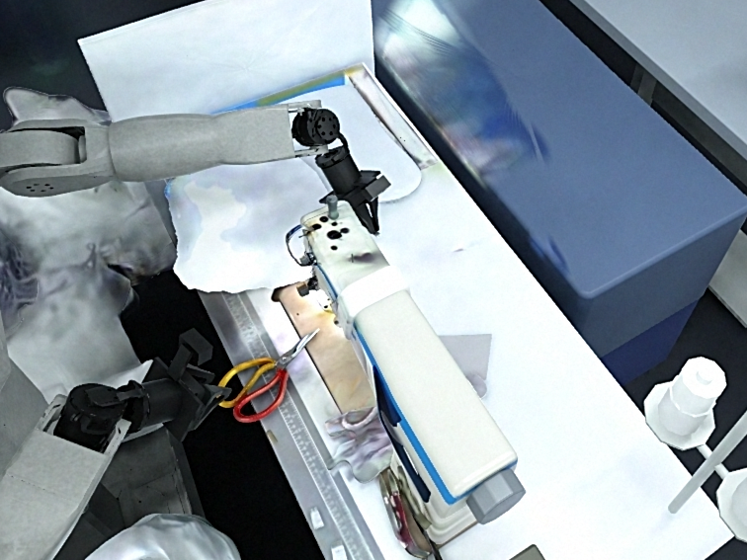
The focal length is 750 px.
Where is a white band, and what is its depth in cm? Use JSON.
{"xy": [349, 295], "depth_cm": 105.9}
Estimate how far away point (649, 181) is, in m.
1.58
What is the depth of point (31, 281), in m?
1.57
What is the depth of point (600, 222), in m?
1.50
